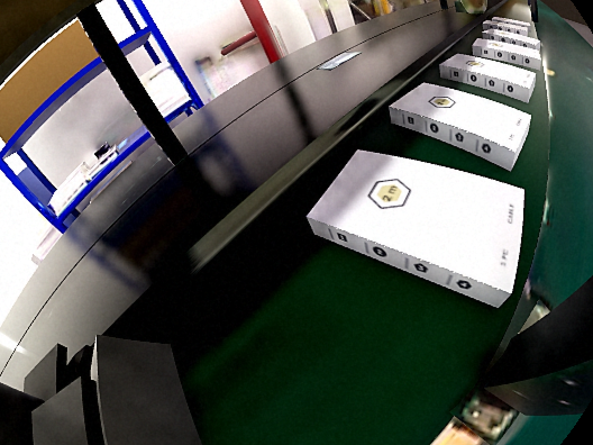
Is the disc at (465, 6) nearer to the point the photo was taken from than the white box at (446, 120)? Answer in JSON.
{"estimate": false}
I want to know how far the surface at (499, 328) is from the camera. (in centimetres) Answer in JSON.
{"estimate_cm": 13.6}
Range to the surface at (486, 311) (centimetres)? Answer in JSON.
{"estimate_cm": 14.9}
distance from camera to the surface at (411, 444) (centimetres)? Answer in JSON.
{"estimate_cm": 11.0}
